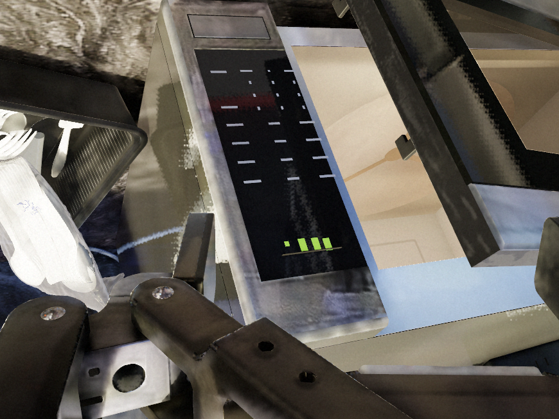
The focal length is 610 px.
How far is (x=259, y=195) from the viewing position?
1.479 feet

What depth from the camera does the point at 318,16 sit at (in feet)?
2.084

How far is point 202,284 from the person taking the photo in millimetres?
121

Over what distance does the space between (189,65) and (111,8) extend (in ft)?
0.374

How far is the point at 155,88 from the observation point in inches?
22.82

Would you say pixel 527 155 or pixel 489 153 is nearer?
pixel 489 153

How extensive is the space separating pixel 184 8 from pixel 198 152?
0.489 feet

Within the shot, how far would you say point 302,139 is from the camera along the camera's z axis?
19.43 inches

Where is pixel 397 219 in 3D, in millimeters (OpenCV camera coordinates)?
(202, 18, 1047)

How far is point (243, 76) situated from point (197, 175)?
0.099 meters

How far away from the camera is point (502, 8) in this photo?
557 millimetres

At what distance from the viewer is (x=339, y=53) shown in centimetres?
62.3

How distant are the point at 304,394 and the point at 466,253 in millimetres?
306

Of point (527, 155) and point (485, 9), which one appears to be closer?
point (527, 155)

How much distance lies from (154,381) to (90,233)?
2.722 ft

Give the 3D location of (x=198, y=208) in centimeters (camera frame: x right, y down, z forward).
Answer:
(-6.5, -0.1, 48.0)

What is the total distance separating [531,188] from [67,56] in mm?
435

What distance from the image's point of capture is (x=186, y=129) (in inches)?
19.34

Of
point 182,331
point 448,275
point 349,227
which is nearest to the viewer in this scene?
point 182,331

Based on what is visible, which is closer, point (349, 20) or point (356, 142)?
point (349, 20)

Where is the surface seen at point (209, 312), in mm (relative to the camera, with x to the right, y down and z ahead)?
(-12, 18, 106)

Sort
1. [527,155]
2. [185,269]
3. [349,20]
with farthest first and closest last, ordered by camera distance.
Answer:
[349,20] > [527,155] > [185,269]

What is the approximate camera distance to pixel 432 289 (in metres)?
0.491
